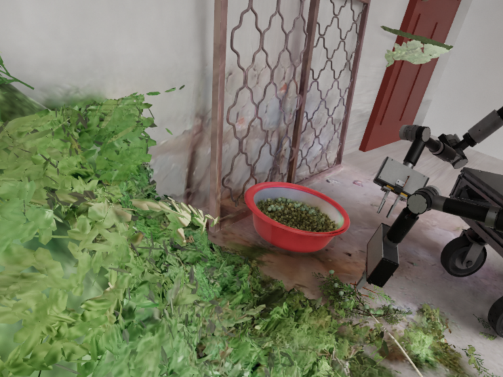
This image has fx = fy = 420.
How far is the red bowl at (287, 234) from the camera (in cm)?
138.8
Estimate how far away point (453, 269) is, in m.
1.505
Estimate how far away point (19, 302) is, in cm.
44.6
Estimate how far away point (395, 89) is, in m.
2.738
